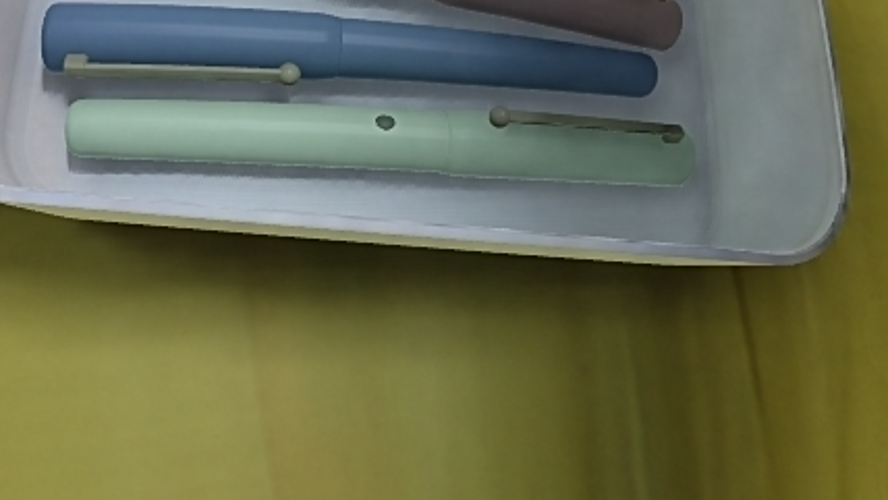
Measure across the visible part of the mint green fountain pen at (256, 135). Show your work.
Actual size ≈ 1.2 cm
Endpoints: (255, 163), (258, 101)
Apparent size = sqrt((258 - 255)^2 + (163 - 101)^2) = 62 px
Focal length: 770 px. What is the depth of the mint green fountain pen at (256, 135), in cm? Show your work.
Depth = focal length * actual size / apparent size = 770 * 1.2 / 62 = 14.9 cm
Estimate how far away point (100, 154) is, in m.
0.14
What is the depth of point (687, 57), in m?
0.20
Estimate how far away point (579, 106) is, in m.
0.19
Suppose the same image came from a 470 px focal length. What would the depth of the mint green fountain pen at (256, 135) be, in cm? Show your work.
Depth = focal length * actual size / apparent size = 470 * 1.2 / 62 = 9.1 cm
